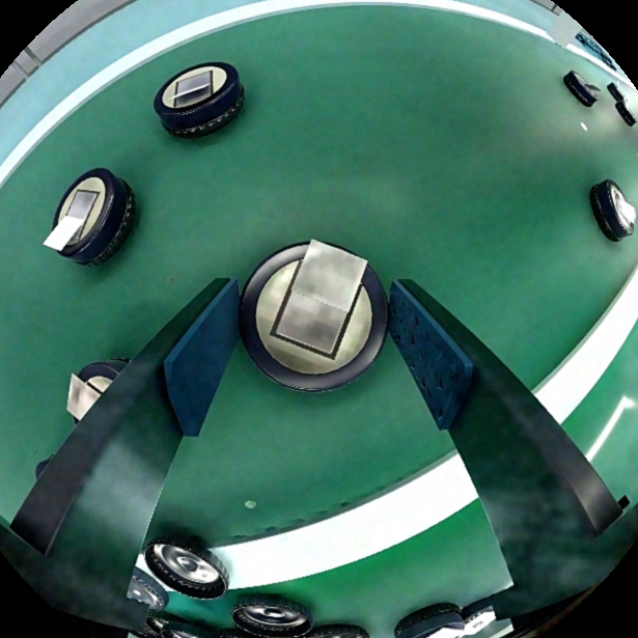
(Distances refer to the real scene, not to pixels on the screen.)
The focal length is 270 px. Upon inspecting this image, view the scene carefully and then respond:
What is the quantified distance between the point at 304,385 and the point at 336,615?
187 millimetres

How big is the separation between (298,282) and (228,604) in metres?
0.218

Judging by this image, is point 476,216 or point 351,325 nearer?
point 351,325

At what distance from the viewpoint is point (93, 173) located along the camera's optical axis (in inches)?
3.82

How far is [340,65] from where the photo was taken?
0.436ft

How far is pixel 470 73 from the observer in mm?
139

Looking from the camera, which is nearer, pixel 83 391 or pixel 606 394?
pixel 83 391

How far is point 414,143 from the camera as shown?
0.130 m

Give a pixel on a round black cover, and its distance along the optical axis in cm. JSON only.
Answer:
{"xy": [179, 567], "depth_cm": 10.4}

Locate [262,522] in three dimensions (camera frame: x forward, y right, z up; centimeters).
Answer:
(11.5, -2.9, -10.9)

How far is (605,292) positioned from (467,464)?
22.8cm

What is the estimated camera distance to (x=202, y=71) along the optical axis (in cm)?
10.3

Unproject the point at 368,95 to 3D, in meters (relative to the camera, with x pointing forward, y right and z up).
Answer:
(0.131, 0.033, 0.144)

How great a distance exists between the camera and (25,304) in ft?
0.377

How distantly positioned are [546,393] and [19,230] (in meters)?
0.408

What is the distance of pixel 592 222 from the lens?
13.5cm

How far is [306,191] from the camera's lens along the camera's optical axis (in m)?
0.126
